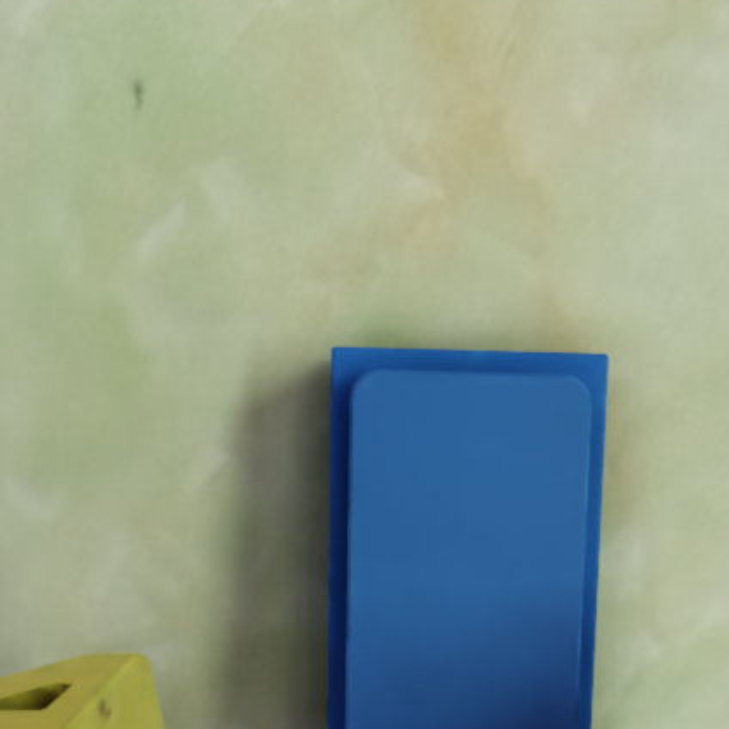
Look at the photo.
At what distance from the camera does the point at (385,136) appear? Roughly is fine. 14 centimeters
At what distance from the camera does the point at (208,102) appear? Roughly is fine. 14 centimeters
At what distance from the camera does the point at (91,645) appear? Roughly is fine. 14 centimeters
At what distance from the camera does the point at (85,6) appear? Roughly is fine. 14 centimeters
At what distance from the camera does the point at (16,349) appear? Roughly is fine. 14 centimeters
